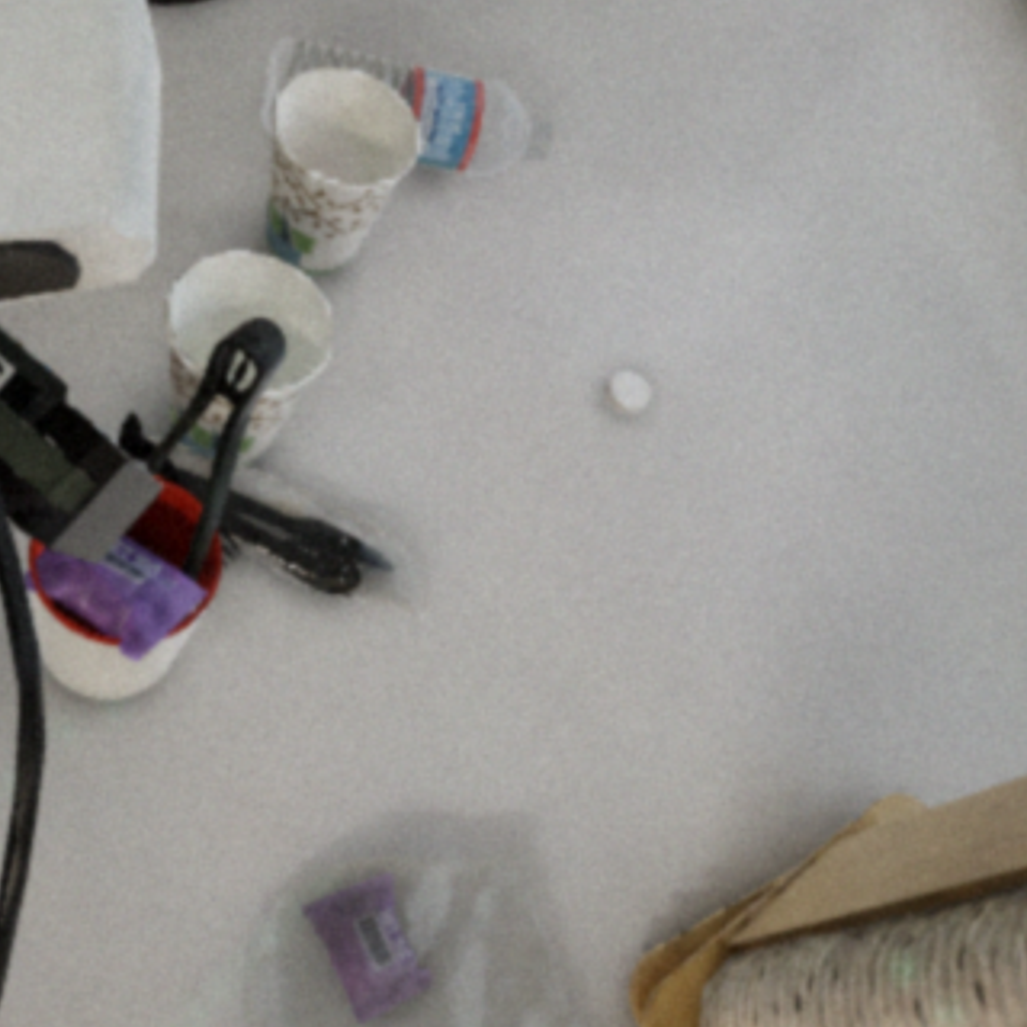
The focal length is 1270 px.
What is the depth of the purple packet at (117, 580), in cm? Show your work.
Actual span: about 4.2 cm
Opposite edges: (86, 619), (144, 547)
Span in the image = sqrt((144 - 86)^2 + (619 - 547)^2) = 92 px
Depth = focal length * actual span / span in the image = 1270 * 4.2 / 92 = 58.0 cm
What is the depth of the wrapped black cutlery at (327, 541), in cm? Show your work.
Actual span: about 5.1 cm
Opposite edges: (305, 586), (343, 510)
Span in the image = sqrt((343 - 305)^2 + (586 - 510)^2) = 85 px
Depth = focal length * actual span / span in the image = 1270 * 5.1 / 85 = 76.2 cm
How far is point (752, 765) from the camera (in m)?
0.740
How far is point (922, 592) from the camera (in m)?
0.825
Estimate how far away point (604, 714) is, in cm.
73.2
